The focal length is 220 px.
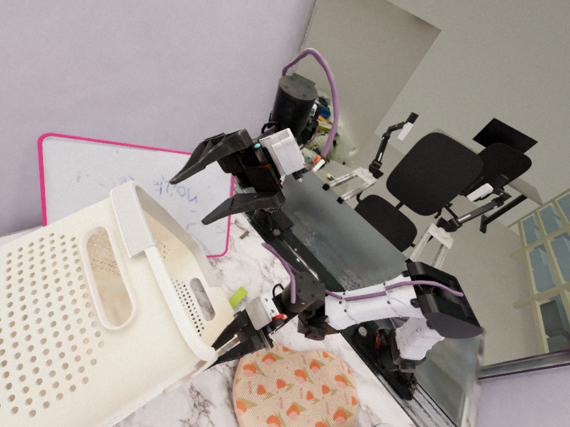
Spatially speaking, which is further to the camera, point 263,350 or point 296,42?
point 296,42

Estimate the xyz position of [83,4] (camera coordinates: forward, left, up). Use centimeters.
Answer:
(41.6, 37.9, 39.9)

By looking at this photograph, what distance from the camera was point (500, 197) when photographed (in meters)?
1.009

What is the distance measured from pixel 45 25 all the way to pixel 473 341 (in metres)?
1.472

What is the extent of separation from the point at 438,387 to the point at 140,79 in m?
1.208

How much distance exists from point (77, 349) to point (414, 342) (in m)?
0.562

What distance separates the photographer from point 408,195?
1685mm

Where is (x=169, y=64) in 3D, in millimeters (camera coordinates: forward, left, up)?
(575, 300, 396)

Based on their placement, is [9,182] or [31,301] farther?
[9,182]

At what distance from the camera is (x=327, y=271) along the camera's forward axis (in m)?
0.804

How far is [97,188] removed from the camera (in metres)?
0.533

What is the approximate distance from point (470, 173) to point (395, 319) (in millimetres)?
1274

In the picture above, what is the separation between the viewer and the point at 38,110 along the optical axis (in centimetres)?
48.6

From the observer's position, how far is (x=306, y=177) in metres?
1.163

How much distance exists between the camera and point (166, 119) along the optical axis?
674 millimetres

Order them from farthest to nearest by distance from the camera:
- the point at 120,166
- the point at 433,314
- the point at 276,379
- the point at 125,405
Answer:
1. the point at 120,166
2. the point at 276,379
3. the point at 433,314
4. the point at 125,405

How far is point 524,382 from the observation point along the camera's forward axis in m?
0.611
